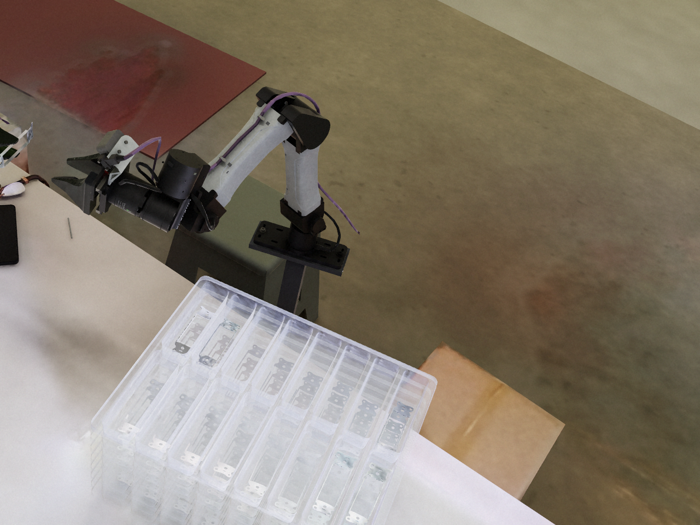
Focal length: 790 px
Roughly how far is the point at (163, 190) from the point at (261, 278) in the actual scene, in m? Use a full sentence. The point at (163, 190) and the point at (261, 278) are 0.85 meters apart.
Roughly how far is the metal bracket near (374, 468) from the point at (521, 453) in the actual scene, in m? Use a full sentence. The metal bracket near (374, 468) and the point at (521, 453) are 0.73 meters apart.
Roughly how far is the point at (191, 95) from the point at (489, 426) in the actual scene, in m? Use a full sentence. The point at (191, 95) and the point at (489, 426) are 2.04 meters apart.
Roughly how far is the point at (227, 325) from the point at (169, 205) in the actual scene, in m? Use a full sentence. The point at (227, 325) and the point at (169, 205) are 0.21 meters apart.
Tell me the distance from the viewpoint to the point at (169, 205). [m] Answer in a sentence. The distance between the camera and the point at (169, 205) comes out to 1.26 meters.
What's the camera depth reading for the metal bracket near (374, 468), in m? Use a full sentence. The range from the camera to the metal bracket near (374, 468) is 1.18 meters.
Estimate the camera's range to the point at (163, 190). [m] Tell me briefly. The point at (163, 190) sits 1.24 meters from the camera.
Identify whichever of the point at (261, 278) and the point at (191, 95) lies farther from the camera. Use a full sentence. Checking the point at (261, 278) against the point at (191, 95), the farther from the camera turns out to be the point at (191, 95).
